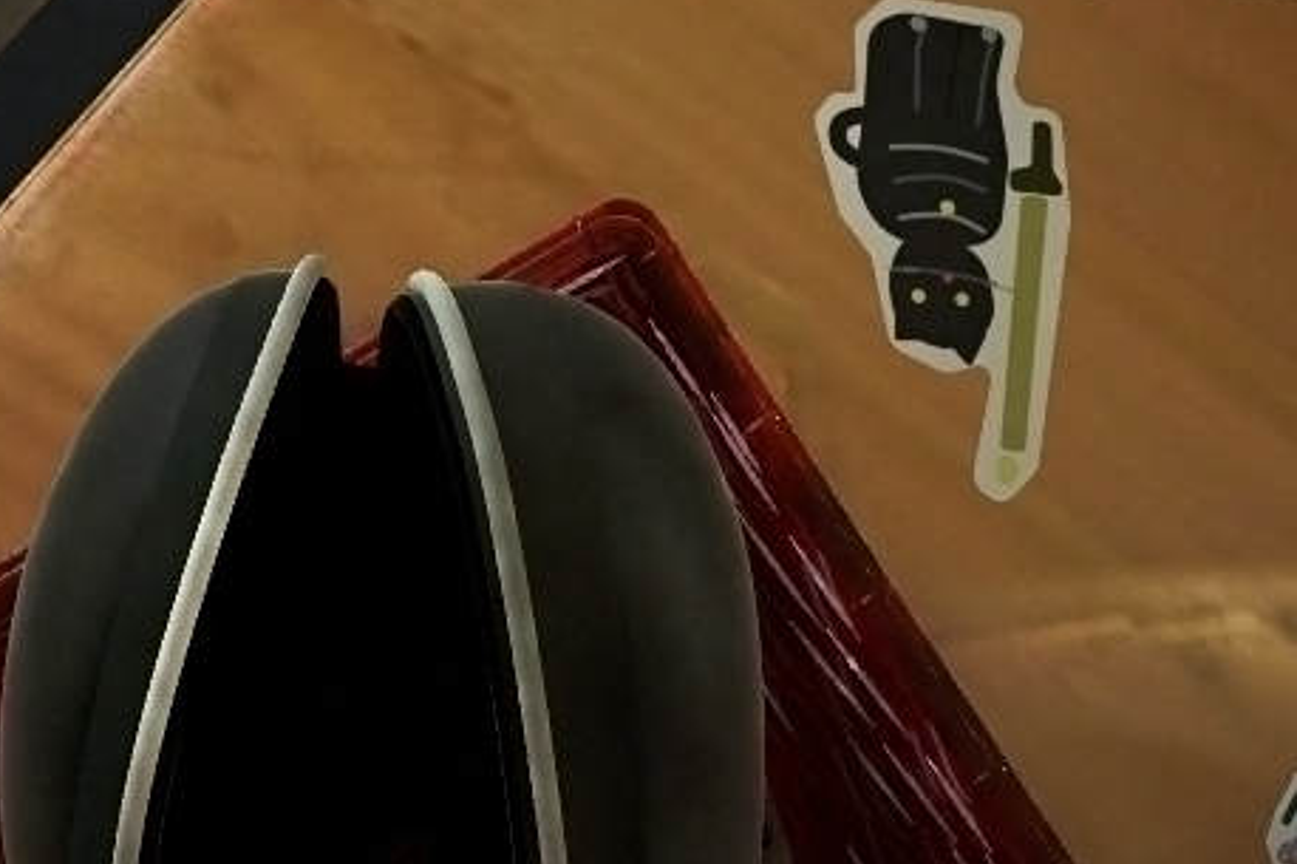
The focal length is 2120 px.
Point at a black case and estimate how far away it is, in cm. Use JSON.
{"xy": [321, 531], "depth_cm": 23.7}
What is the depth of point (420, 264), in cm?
38.4
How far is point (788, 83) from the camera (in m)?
0.399
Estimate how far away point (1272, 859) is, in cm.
37.4
